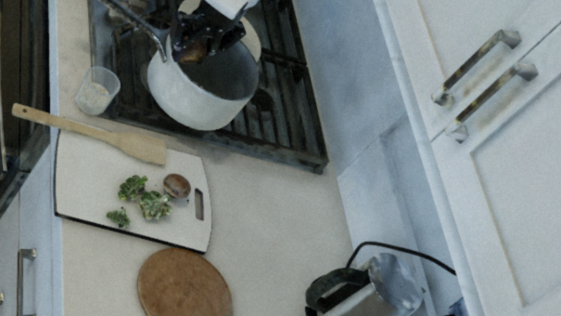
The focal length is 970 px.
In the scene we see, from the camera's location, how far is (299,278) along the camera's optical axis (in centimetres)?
183.9

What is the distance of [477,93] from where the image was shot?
1.304 m

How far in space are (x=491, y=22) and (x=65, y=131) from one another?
792mm

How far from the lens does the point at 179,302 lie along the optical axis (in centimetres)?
163.7

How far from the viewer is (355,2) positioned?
2160 millimetres

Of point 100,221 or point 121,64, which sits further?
point 121,64

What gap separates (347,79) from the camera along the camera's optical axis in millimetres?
2122

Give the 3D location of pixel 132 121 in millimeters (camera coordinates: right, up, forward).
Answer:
(-282, 70, 1830)

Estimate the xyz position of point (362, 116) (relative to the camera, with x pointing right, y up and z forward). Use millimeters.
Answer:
(172, 87, 2044)

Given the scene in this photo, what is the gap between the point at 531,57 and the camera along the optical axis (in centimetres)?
123.1

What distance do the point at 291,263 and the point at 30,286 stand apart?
1.597 ft

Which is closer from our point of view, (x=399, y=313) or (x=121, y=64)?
(x=399, y=313)

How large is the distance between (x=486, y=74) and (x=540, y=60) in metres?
0.094

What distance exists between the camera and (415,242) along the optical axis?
184.5 cm

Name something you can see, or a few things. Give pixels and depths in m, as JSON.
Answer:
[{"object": "steel electric kettle", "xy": [334, 302], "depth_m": 1.719}, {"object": "hob grate", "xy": [297, 67], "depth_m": 2.157}]

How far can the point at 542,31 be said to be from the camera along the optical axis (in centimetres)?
122.5

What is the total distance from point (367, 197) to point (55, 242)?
0.662 meters

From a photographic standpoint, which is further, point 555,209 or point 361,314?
point 361,314
